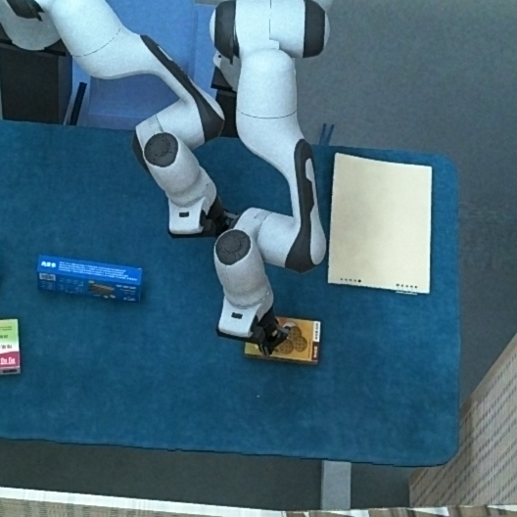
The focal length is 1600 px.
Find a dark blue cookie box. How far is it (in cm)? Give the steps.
Location: (116, 283)
Edge pixels: (37, 272), (140, 286)
Size in pixels = sqrt((140 - 37)^2 + (286 - 272)^2) = 104 px
Actual size: about 21.1 cm
Depth = focal length * actual size / size in pixels = 1600 * 21.1 / 104 = 324.6 cm
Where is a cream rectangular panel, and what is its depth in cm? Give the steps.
Location: (372, 222)
Edge pixels: (331, 221), (430, 226)
Size in pixels = sqrt((430 - 331)^2 + (226 - 221)^2) = 99 px
Actual size: about 21.7 cm
Depth = focal length * actual size / size in pixels = 1600 * 21.7 / 99 = 350.7 cm
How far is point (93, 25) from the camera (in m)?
2.906
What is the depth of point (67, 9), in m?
2.891
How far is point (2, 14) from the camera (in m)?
3.530
